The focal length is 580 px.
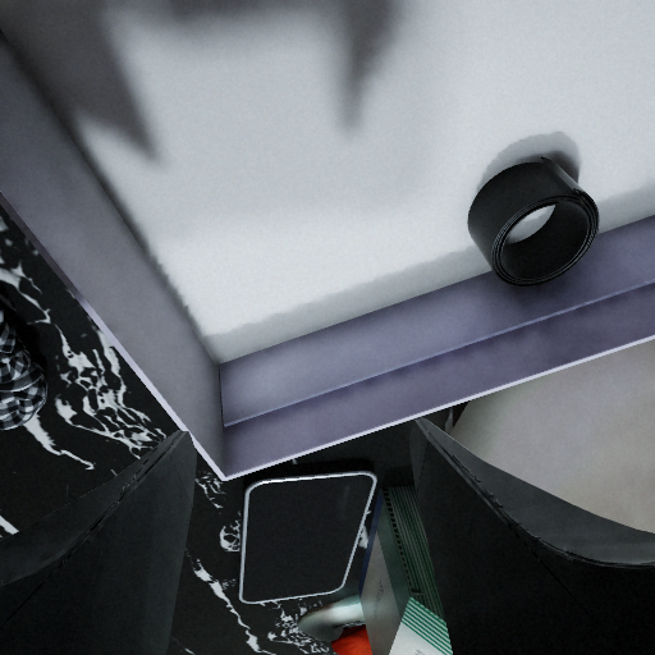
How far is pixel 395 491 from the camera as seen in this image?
0.350 meters

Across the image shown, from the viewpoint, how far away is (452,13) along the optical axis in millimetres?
174

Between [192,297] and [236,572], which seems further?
[236,572]

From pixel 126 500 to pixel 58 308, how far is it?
0.146 m

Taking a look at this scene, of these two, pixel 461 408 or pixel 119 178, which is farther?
pixel 461 408

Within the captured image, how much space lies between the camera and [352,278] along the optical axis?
234mm

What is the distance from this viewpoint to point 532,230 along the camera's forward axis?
23.5 cm

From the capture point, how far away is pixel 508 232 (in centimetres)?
20.3

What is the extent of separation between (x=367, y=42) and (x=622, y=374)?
158 mm

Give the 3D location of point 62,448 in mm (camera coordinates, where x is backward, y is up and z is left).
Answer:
(-275, -57, 125)

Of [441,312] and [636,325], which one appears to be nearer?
[636,325]

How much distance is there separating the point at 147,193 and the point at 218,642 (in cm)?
39.9

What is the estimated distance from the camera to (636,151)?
0.718 feet

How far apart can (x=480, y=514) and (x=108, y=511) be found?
59 mm

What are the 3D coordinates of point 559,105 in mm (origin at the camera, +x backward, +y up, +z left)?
(-200, 76, -80)

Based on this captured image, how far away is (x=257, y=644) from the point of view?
478mm

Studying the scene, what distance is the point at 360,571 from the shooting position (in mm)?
423
